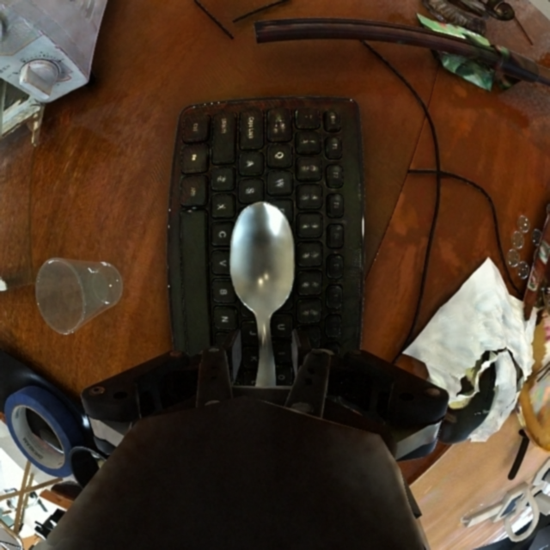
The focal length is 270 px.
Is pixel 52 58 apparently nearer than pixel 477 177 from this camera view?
Yes

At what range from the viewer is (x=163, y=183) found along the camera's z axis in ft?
0.627

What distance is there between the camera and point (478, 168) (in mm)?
188

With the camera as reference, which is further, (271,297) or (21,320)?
(21,320)

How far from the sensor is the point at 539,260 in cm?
17.0

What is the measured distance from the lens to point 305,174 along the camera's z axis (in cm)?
17.0

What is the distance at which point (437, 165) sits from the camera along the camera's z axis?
18.5 centimetres

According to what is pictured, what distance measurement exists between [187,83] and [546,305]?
38.7 cm

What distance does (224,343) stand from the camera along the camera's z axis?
0.484ft

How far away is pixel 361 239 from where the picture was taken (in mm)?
176

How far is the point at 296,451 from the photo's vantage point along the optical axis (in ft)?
0.106

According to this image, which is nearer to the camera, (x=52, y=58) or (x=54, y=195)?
(x=52, y=58)

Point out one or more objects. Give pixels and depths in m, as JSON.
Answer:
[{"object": "crumpled white cloth", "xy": [486, 326], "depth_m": 0.172}, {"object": "dark rod", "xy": [283, 31], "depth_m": 0.130}, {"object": "black cable", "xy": [417, 315], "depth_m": 0.198}, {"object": "metal spoon", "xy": [253, 238], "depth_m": 0.169}, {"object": "clear cup", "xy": [84, 291], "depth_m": 0.139}, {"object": "blue tape roll", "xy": [14, 405], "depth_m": 0.174}]

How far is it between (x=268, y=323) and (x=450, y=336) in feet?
0.476

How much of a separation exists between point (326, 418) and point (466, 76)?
310mm

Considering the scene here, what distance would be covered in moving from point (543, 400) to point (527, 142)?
0.281 meters

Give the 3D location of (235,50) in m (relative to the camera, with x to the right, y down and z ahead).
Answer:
(-0.033, -0.192, 0.178)

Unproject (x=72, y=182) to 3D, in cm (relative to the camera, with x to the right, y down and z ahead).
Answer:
(-18.1, -8.3, 19.0)
